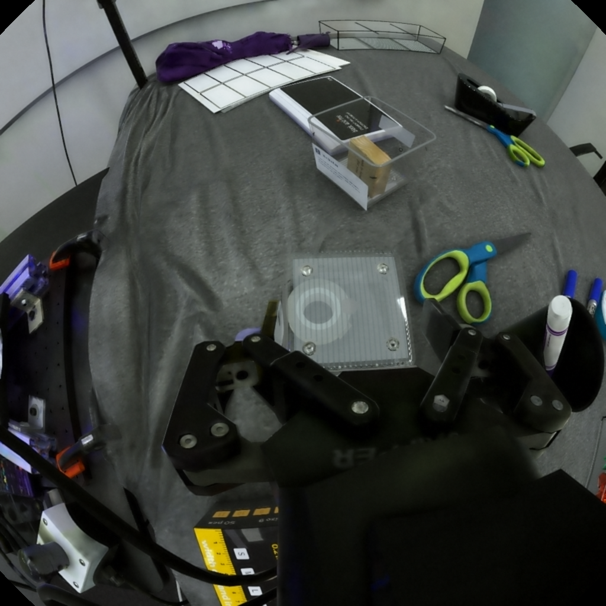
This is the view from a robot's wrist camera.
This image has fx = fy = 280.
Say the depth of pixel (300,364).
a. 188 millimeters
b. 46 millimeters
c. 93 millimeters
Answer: c. 93 millimeters
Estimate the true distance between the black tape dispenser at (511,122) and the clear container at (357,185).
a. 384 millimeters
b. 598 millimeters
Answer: a. 384 millimeters
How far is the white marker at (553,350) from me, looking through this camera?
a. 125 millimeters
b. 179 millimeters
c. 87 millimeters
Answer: a. 125 millimeters
